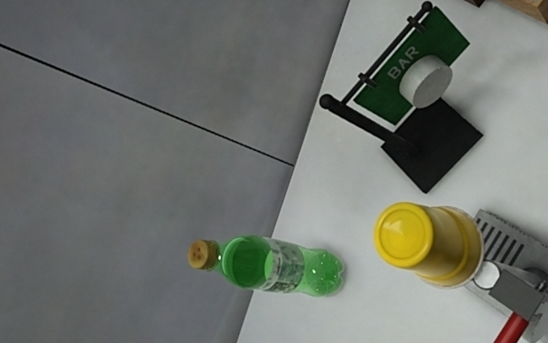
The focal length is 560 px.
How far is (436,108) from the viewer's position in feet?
2.316

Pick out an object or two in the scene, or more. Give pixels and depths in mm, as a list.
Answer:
- yellow cup [410, 234]: 437 mm
- green plastic soda bottle [283, 269]: 645 mm
- light grey disc [413, 85]: 581 mm
- sign [431, 134]: 703 mm

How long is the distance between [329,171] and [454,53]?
0.261m

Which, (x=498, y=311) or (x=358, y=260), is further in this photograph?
(x=358, y=260)

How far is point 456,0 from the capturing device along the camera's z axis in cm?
73.5

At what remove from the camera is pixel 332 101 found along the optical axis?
0.551 meters

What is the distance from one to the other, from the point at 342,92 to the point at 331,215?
0.182 m

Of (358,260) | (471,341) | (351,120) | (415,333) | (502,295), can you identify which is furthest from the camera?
(358,260)

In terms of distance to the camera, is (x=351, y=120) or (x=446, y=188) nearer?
(x=351, y=120)

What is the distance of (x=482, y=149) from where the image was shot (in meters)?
0.670

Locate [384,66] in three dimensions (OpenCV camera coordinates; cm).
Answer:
(11.5, -10.7, 56.5)

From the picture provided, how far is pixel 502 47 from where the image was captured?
26.84 inches

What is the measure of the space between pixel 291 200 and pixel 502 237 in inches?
12.45

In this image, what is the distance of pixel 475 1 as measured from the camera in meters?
0.698

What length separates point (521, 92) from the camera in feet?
2.149

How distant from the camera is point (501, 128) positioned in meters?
0.661

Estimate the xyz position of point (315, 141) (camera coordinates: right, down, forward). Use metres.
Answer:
(0.065, -0.044, 0.833)

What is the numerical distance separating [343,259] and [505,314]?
224 millimetres
